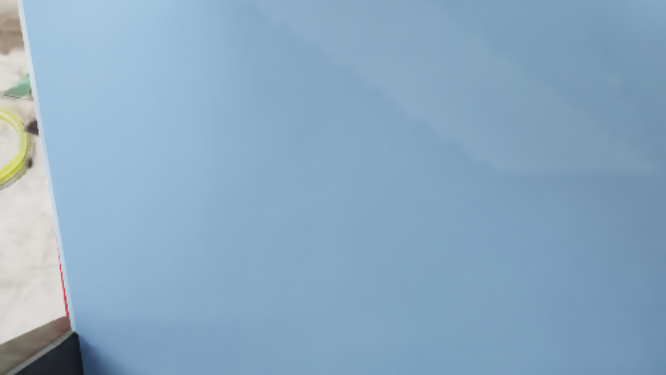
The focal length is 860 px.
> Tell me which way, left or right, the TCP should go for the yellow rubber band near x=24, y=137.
left
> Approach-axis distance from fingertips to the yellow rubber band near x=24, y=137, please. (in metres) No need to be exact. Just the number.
0.15
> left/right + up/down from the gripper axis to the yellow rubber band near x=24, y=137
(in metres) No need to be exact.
left 0.10; down 0.03
